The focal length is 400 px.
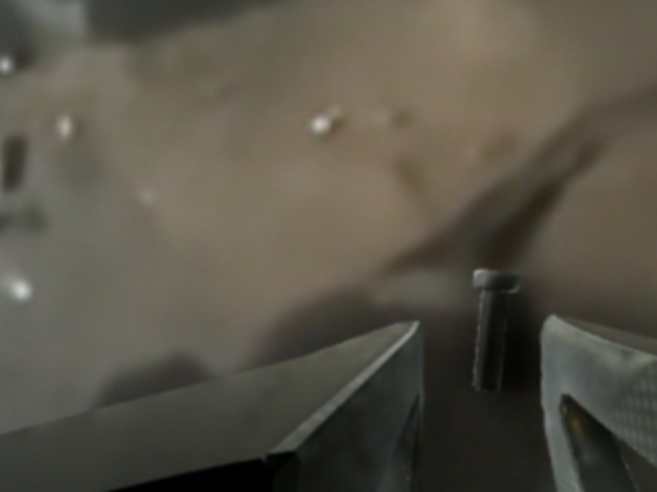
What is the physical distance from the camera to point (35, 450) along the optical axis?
19 millimetres

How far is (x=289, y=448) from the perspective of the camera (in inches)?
0.63

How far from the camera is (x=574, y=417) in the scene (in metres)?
0.047

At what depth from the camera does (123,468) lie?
16mm

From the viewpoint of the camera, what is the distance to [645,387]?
0.087 feet

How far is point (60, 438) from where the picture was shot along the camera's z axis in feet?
0.068

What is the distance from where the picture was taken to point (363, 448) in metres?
0.024

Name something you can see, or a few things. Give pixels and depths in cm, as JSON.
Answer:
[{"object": "bolt", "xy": [487, 279], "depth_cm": 6.9}]
